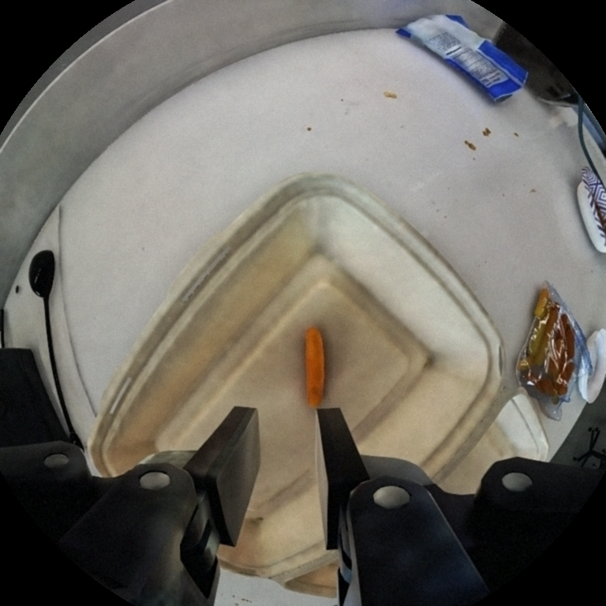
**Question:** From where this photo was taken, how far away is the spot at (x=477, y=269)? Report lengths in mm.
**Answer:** 142

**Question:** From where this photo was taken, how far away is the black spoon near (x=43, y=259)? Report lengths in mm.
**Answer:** 129

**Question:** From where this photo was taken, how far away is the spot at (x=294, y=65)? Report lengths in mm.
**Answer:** 153

